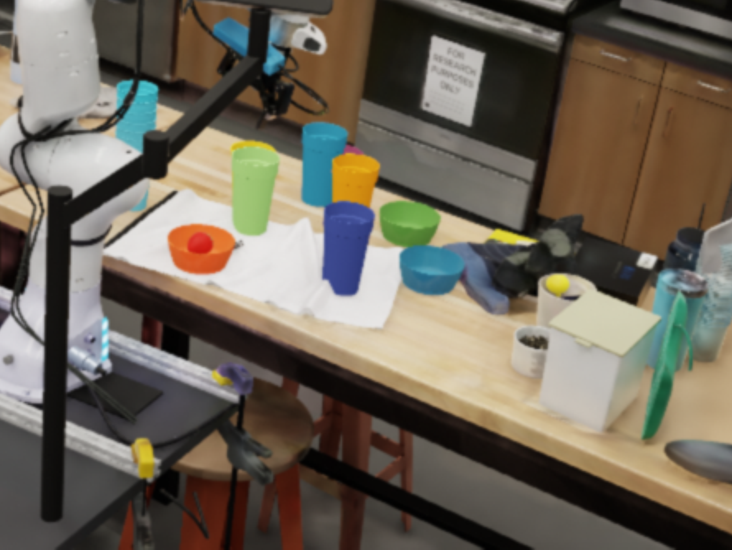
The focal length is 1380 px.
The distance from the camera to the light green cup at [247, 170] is 2.52 m.
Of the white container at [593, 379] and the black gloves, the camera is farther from the black gloves.
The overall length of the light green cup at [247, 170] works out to 0.17 m.
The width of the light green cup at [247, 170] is 0.07 m.
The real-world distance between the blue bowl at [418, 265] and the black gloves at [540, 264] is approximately 0.23 m.
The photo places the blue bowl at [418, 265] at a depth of 2.55 m.
